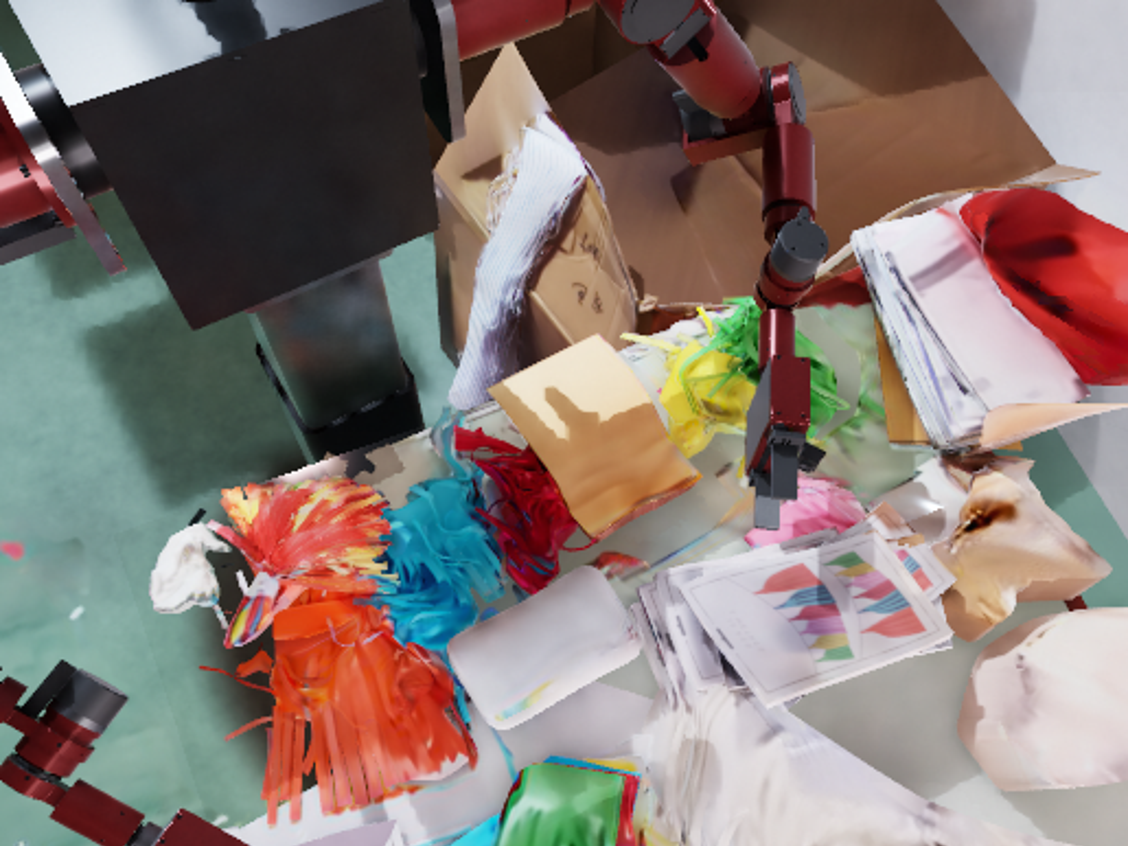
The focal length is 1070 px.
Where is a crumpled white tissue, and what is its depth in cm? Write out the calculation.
Position in the image: (171, 586)
Opposite edges: (177, 613), (201, 524)
Size in the image = sqrt((201 - 177)**2 + (613 - 524)**2) = 92 px
True size ~ 11.1 cm
Distance from the camera = focal length * true size / size in the image = 1070 * 11.1 / 92 = 129.1 cm
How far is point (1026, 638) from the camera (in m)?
1.34
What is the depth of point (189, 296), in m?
1.06
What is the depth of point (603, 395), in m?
1.42
